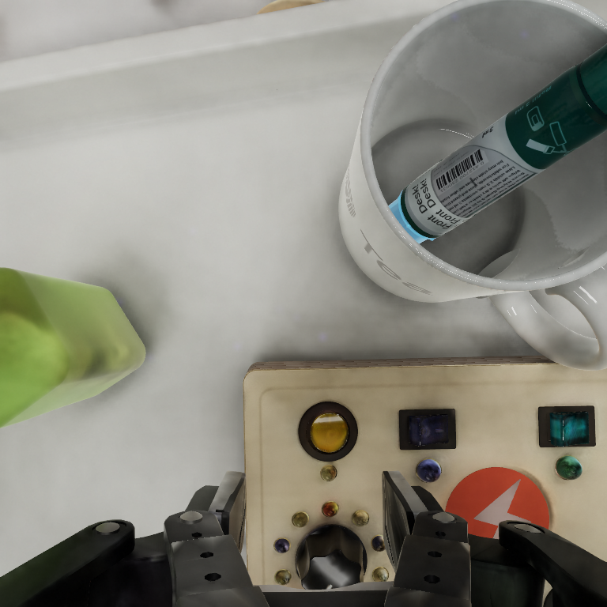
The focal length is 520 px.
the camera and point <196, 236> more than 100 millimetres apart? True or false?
True.
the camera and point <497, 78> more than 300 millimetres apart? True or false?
False.
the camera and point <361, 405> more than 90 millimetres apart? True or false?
True.
